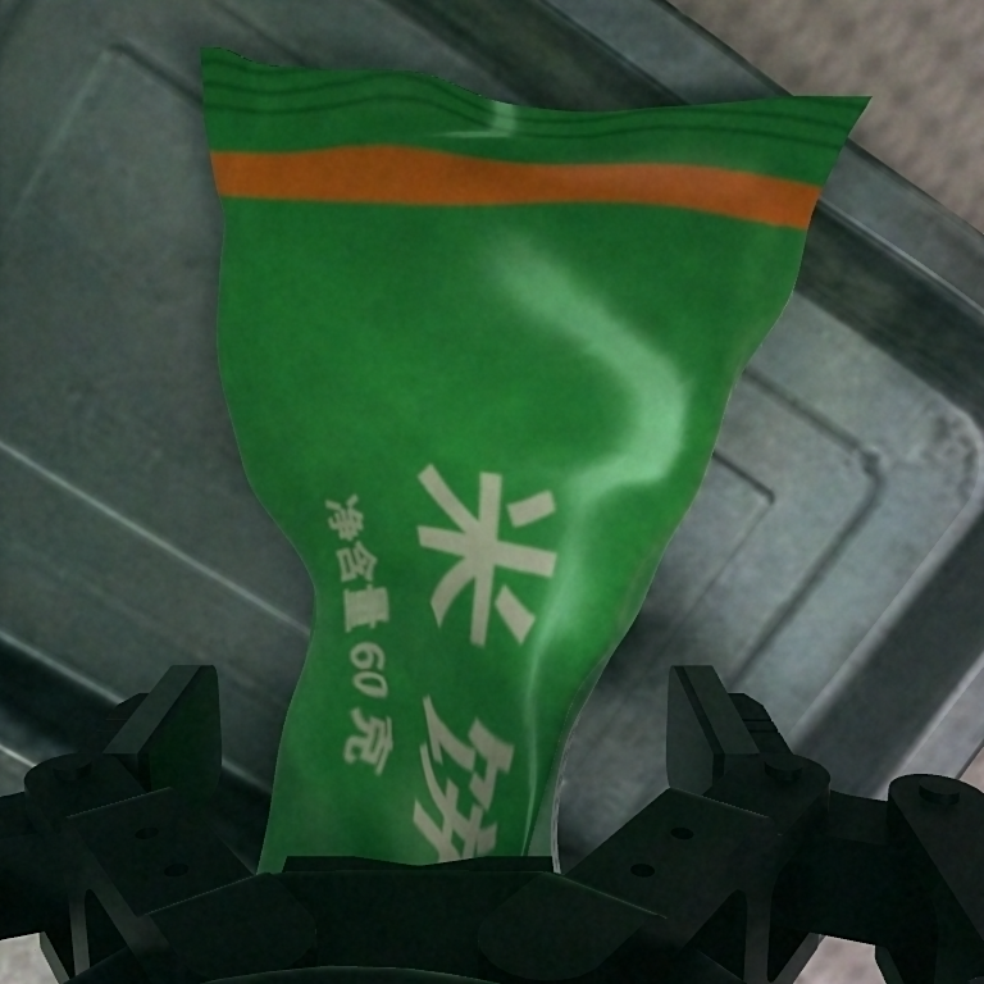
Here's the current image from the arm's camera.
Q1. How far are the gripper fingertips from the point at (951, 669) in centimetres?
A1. 9.5 cm

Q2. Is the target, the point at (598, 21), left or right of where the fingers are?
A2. right

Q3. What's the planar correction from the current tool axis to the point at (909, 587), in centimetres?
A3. 9.1 cm to the right, 1.5 cm up

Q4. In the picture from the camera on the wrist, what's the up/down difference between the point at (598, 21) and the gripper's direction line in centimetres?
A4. 11.6 cm up

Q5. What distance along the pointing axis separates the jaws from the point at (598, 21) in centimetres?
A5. 0.7 cm

